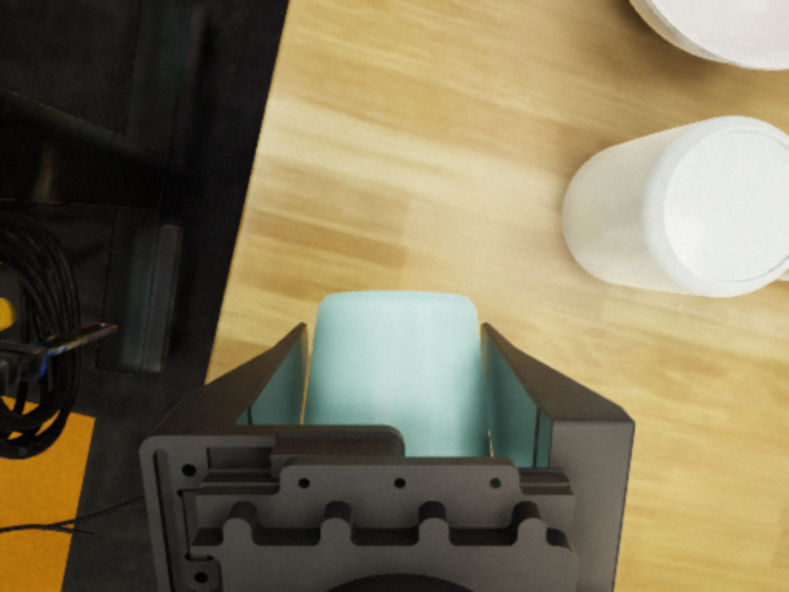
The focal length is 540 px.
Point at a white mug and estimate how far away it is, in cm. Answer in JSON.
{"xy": [643, 199], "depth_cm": 20.5}
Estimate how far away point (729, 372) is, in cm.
30.6
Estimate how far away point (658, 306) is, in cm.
29.6
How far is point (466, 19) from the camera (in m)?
0.264
